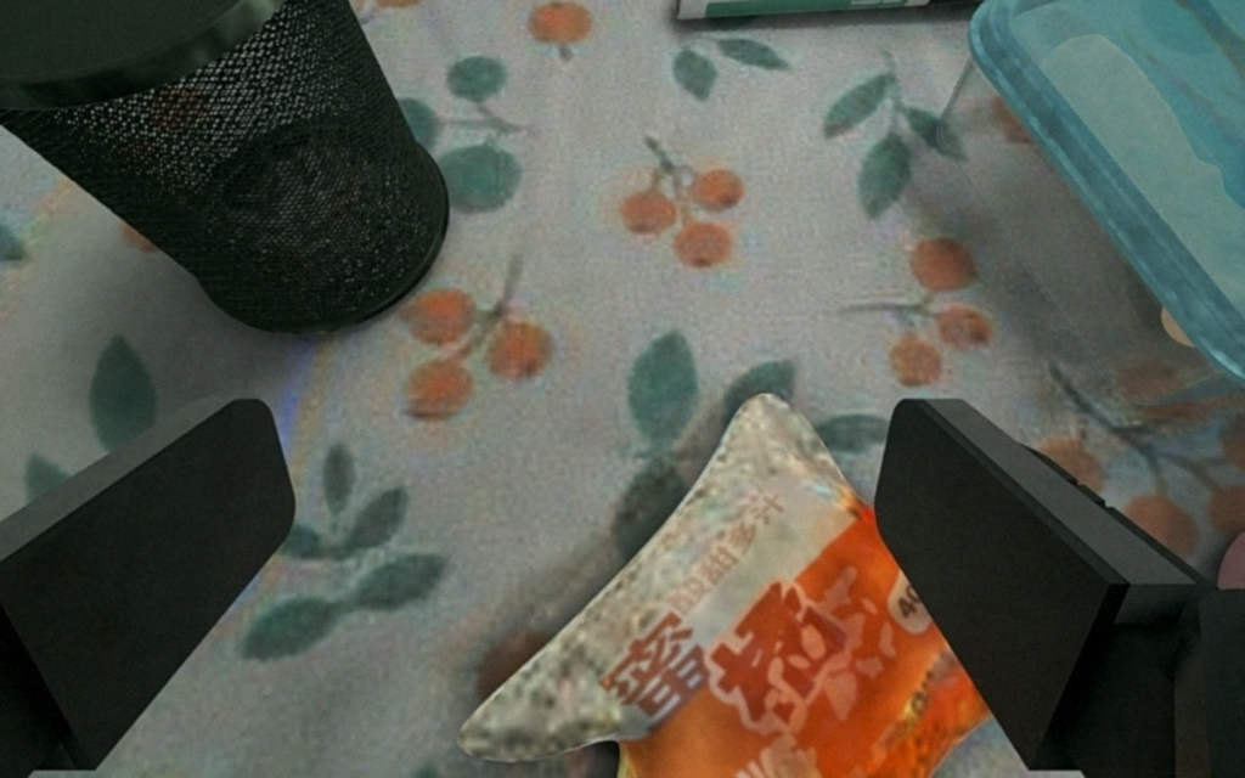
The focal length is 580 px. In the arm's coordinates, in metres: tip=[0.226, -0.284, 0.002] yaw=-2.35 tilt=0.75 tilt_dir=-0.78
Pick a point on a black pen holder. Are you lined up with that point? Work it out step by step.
Black pen holder: pixel (40, 41)
Where the gripper would land if lowered straight down: (601, 512)
Gap right in the image ~ -0.098 m
Gap up in the image ~ 0.069 m
Image right, in the arm's axes = (cos(yaw), sin(yaw)) = (cos(-2.35), sin(-2.35)) = (-0.703, -0.711)
Image up, in the arm's axes = (-sin(yaw), cos(yaw)) = (0.711, -0.703)
Move = gap right * image right + gap up * image up = -0.098 * (-0.703, -0.711) + 0.069 * (0.711, -0.703) = (0.118, 0.021) m
Target = tip + move = (0.226, -0.284) + (0.118, 0.021) = (0.344, -0.263) m
Distance to move = sqrt(0.118**2 + 0.021**2) = 0.120 m
Lined up (within 0.02 m)? 0.120 >= 0.02, so no
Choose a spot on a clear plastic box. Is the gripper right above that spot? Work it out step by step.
Clear plastic box: pixel (1038, 196)
Where the gripper would land if lowered straight down: (601, 512)
Gap right in the image ~ 0.134 m
Gap up in the image ~ 0.094 m
Image right, in the arm's axes = (cos(yaw), sin(yaw)) = (cos(-2.35), sin(-2.35)) = (-0.703, -0.711)
Image up, in the arm's axes = (-sin(yaw), cos(yaw)) = (0.711, -0.703)
Move = gap right * image right + gap up * image up = 0.134 * (-0.703, -0.711) + 0.094 * (0.711, -0.703) = (-0.027, -0.161) m
Target = tip + move = (0.226, -0.284) + (-0.027, -0.161) = (0.199, -0.445) m
Distance to move = sqrt((-0.027)**2 + (-0.161)**2) = 0.163 m
Lined up (within 0.02 m)? 0.163 >= 0.02, so no
